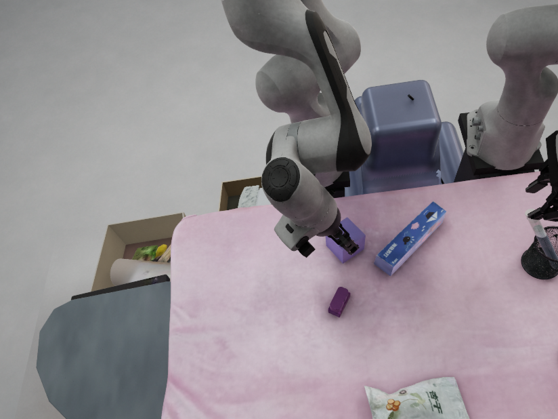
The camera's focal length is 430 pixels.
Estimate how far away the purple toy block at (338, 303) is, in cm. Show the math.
Real size ≈ 6.8 cm
Edge pixels: (333, 314), (346, 288)
Size in pixels = √((346 − 333)² + (314 − 288)²) = 29 px
Depth = focal length × real size ÷ size in pixels = 430 × 6.8 ÷ 29 = 100.8 cm
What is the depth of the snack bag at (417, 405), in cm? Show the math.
Real size ≈ 19.5 cm
Edge pixels: (371, 411), (463, 401)
Size in pixels = √((463 − 371)² + (411 − 401)²) = 93 px
Depth = focal length × real size ÷ size in pixels = 430 × 19.5 ÷ 93 = 90.2 cm
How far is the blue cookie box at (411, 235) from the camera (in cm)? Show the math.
Real size ≈ 21.6 cm
Edge pixels: (380, 268), (440, 206)
Size in pixels = √((440 − 380)² + (268 − 206)²) = 86 px
Depth = focal length × real size ÷ size in pixels = 430 × 21.6 ÷ 86 = 108.0 cm
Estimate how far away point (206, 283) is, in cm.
111.0
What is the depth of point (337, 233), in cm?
89.4
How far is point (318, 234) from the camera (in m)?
0.872
